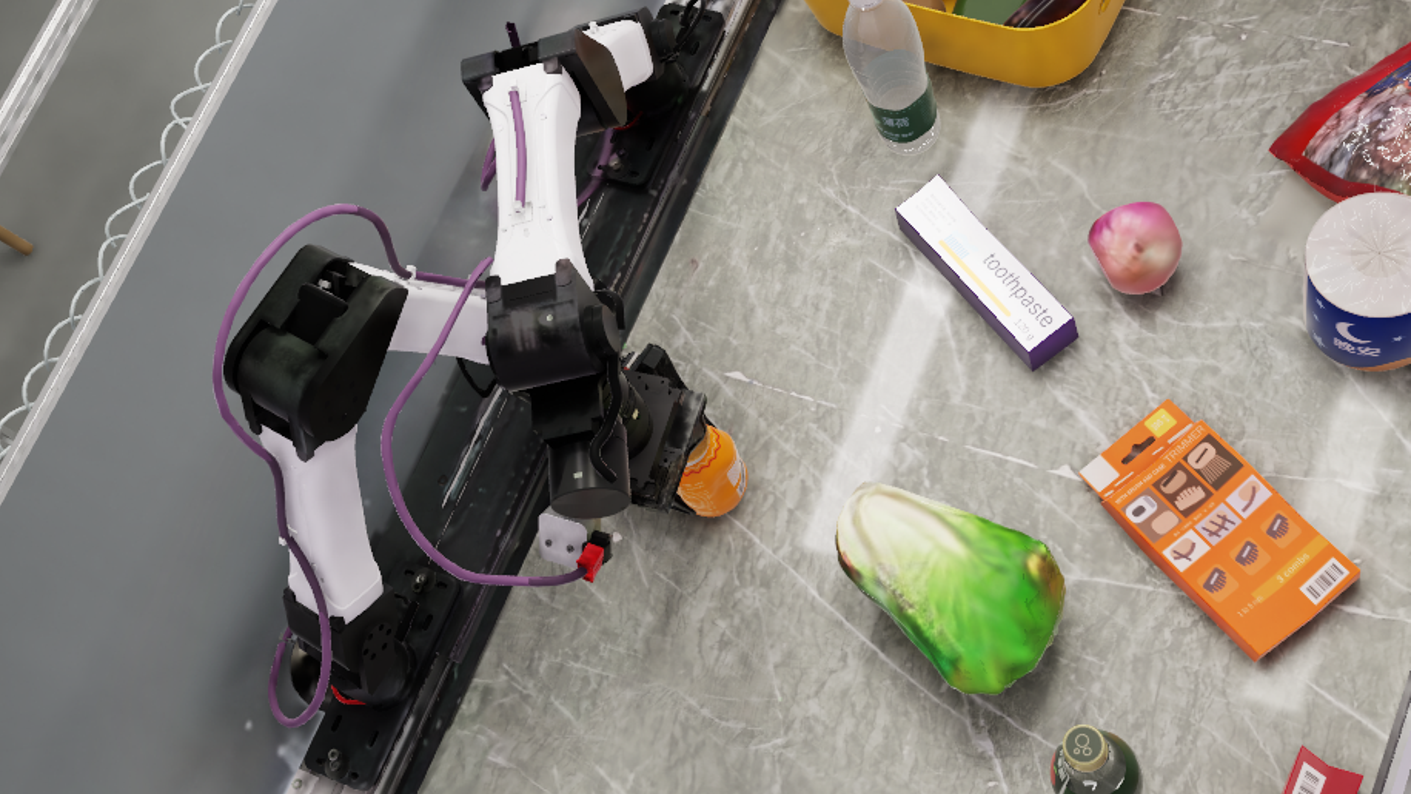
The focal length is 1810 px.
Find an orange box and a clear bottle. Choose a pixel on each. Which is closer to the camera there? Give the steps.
Orange box: at (1279, 558), depth ≈ 138.0 cm
Clear bottle: at (906, 108), depth ≈ 157.6 cm
Depths: 138.0 < 157.6
Answer: orange box
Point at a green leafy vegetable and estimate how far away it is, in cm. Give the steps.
Location: (928, 583)
Edge pixels: (836, 553), (1053, 635)
Apparent size = sqrt((1053 - 836)^2 + (635 - 553)^2) = 232 px
Actual size ≈ 17.7 cm
Depth = focal length * actual size / apparent size = 1810 * 17.7 / 232 = 138.1 cm
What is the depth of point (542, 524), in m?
1.365
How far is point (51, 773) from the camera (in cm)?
167.1
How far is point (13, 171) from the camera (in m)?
3.106
